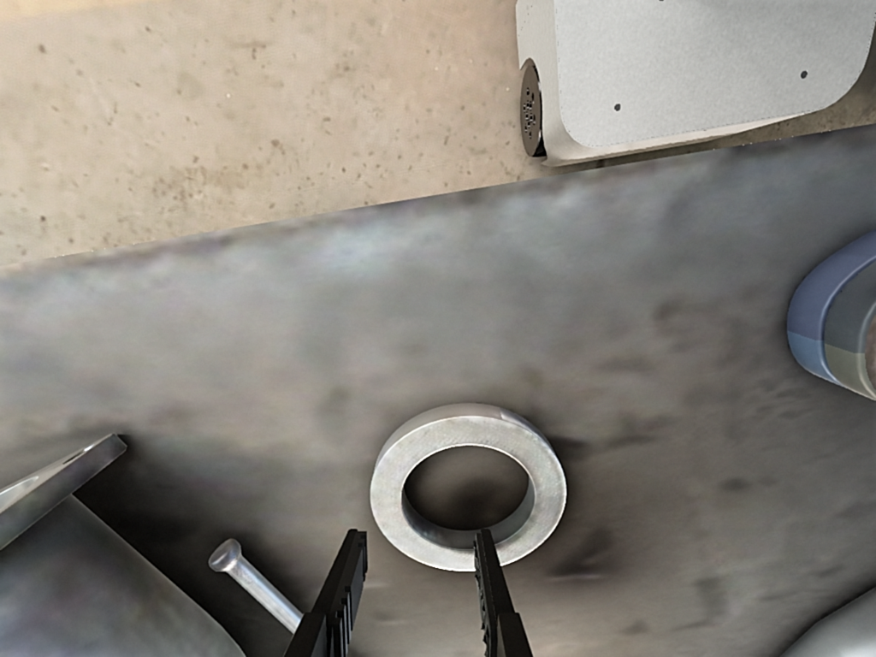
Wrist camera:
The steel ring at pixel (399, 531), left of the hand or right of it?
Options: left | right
left
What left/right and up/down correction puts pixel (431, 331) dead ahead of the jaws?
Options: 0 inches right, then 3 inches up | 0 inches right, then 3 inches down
0 inches right, then 3 inches up
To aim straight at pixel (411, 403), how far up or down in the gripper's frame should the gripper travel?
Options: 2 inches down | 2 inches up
2 inches up
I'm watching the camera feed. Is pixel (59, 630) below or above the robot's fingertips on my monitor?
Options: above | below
below
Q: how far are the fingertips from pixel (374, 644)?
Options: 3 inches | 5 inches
5 inches
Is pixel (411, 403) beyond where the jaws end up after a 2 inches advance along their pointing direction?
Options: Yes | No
No
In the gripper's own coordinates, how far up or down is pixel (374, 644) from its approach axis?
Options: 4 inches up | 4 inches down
4 inches down
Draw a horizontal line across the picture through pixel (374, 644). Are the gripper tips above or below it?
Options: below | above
above
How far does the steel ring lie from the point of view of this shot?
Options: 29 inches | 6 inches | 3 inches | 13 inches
6 inches
